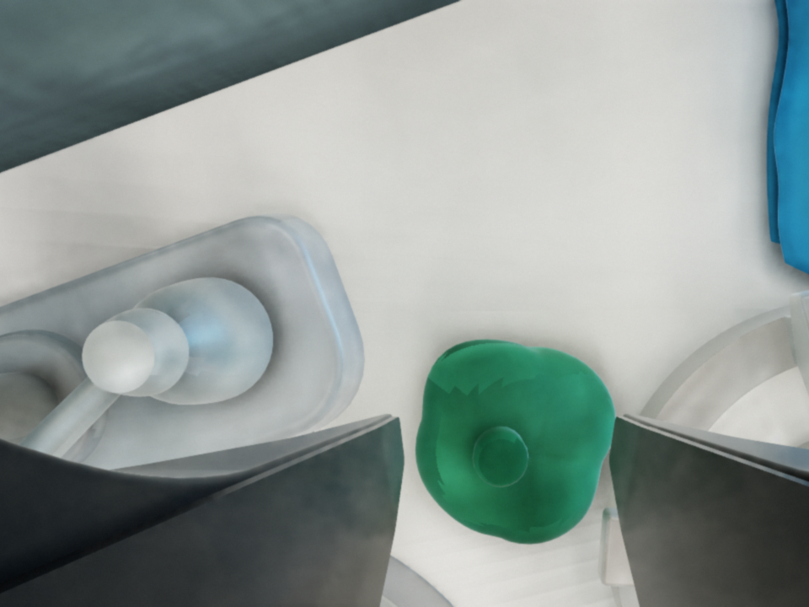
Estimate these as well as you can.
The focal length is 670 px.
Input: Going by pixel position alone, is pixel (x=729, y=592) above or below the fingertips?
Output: Below.
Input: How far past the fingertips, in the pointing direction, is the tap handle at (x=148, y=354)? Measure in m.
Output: 0.014 metres.
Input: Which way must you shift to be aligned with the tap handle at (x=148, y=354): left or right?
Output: Left.
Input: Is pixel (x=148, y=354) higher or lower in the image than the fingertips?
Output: Higher.
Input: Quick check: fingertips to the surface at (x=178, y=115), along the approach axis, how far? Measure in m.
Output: 0.098 metres.
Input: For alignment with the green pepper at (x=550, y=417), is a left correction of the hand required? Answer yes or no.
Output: No.
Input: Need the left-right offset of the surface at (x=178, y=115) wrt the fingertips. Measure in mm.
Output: 88 millimetres left.
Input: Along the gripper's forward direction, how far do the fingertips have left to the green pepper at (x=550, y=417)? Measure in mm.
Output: 30 millimetres.
